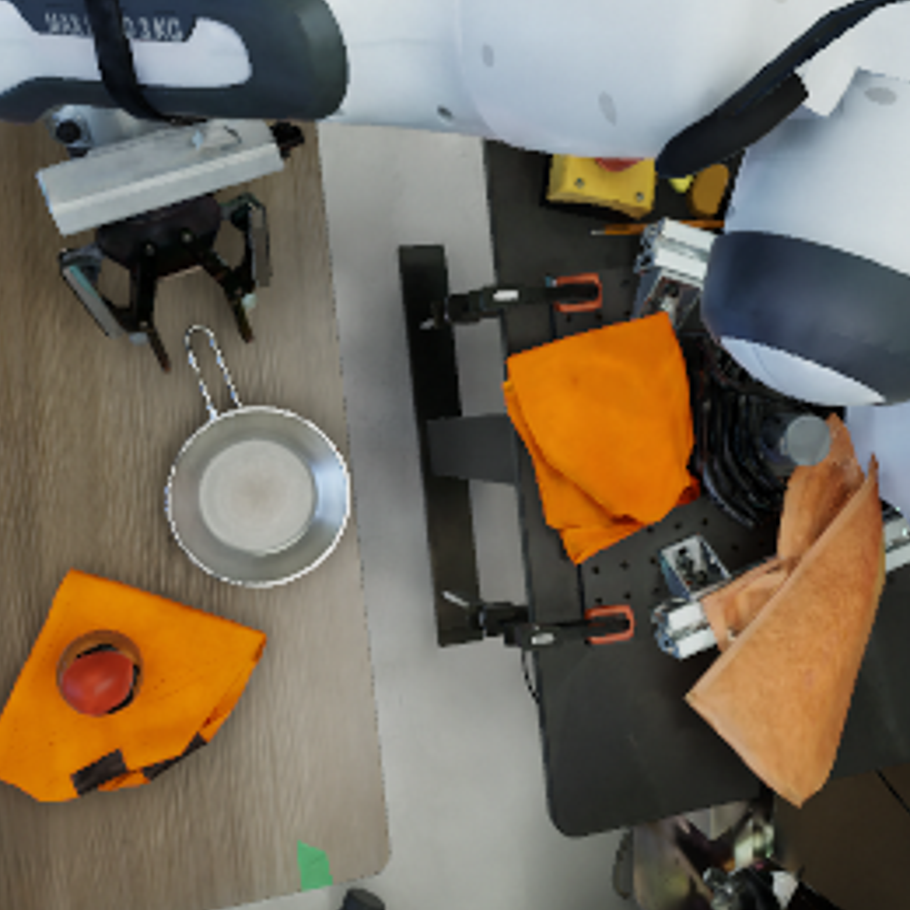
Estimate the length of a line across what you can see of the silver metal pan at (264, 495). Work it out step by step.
True size ≈ 12.5 cm
Edges: (173, 535), (286, 410)
Size in the image = √((286 − 173)² + (535 − 410)²) = 169 px
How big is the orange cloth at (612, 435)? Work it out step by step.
True size ≈ 16.0 cm
Edges: (579, 336), (643, 527)
Size in the image = √((643 − 579)² + (527 − 336)²) = 201 px
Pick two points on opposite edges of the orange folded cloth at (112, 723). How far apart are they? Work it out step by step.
True size ≈ 15.7 cm
Edges: (79, 797), (170, 598)
Size in the image = √((170 − 79)² + (797 − 598)²) = 219 px
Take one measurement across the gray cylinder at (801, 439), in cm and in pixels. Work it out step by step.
True size ≈ 5.5 cm
Edges: (760, 439), (832, 439)
Size in the image = 832 − 760 = 72 px
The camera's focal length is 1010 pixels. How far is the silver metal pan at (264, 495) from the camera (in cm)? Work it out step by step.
Depth = focal length × true size ÷ size in the image = 1010 × 12.5 ÷ 169 = 74.7 cm
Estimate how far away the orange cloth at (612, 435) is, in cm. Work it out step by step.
Depth = focal length × true size ÷ size in the image = 1010 × 16.0 ÷ 201 = 80.4 cm
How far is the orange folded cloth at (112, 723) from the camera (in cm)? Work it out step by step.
Depth = focal length × true size ÷ size in the image = 1010 × 15.7 ÷ 219 = 72.4 cm
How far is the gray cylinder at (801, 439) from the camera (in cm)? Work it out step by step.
Depth = focal length × true size ÷ size in the image = 1010 × 5.5 ÷ 72 = 77.2 cm
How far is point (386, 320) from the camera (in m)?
1.523
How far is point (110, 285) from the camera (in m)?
0.756
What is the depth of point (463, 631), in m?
1.511
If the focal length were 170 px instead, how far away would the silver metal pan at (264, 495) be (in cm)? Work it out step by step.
Depth = focal length × true size ÷ size in the image = 170 × 12.5 ÷ 169 = 12.6 cm
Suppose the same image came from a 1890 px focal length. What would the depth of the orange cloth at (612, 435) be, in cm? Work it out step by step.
Depth = focal length × true size ÷ size in the image = 1890 × 16.0 ÷ 201 = 150.4 cm
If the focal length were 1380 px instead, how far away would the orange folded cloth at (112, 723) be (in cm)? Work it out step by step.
Depth = focal length × true size ÷ size in the image = 1380 × 15.7 ÷ 219 = 98.9 cm
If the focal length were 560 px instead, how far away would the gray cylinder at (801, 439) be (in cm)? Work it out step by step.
Depth = focal length × true size ÷ size in the image = 560 × 5.5 ÷ 72 = 42.8 cm
